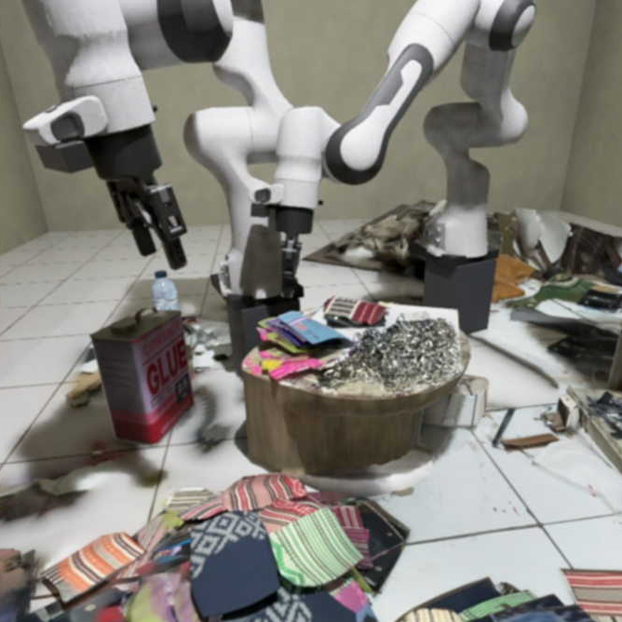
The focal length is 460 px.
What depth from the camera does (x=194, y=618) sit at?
477 millimetres

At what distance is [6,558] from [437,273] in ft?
3.753

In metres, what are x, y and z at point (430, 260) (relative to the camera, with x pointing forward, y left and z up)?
(1.350, -0.352, 0.148)

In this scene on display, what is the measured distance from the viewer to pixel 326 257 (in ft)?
6.943

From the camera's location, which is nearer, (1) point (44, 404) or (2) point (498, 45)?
(2) point (498, 45)

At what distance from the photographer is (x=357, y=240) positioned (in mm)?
2078

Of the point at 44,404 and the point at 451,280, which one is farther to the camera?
the point at 451,280

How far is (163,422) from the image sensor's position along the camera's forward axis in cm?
93.6

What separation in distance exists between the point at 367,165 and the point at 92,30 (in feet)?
1.427

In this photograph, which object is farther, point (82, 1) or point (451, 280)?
point (451, 280)

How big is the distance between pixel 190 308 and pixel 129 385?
77.5cm

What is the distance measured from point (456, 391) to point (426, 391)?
0.233 m

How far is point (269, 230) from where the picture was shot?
0.998 meters

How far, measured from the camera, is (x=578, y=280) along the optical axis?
1.651 m

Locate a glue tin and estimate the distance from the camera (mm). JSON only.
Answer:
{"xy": [138, 368], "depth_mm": 854}

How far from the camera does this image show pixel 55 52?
0.461 metres

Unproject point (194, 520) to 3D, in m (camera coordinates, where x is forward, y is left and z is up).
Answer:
(0.646, 0.164, -0.294)

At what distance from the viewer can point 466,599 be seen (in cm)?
59.3
